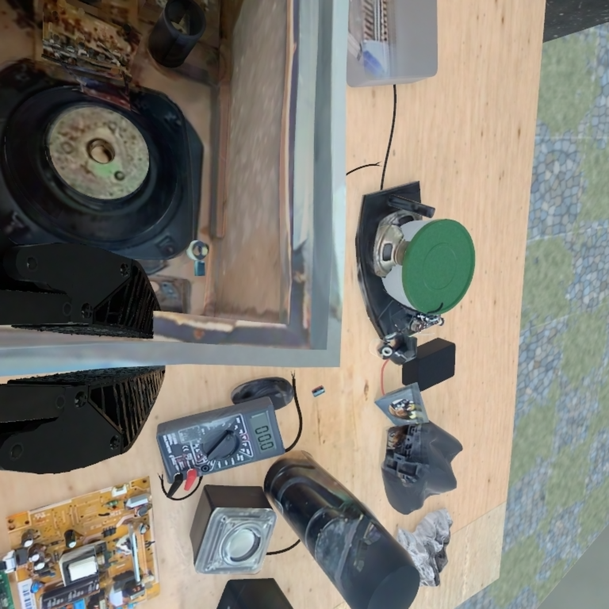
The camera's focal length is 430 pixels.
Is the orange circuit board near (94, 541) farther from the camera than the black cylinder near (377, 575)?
yes

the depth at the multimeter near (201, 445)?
440 millimetres

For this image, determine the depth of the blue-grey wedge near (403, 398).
555 millimetres

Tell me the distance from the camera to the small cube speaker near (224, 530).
435 millimetres

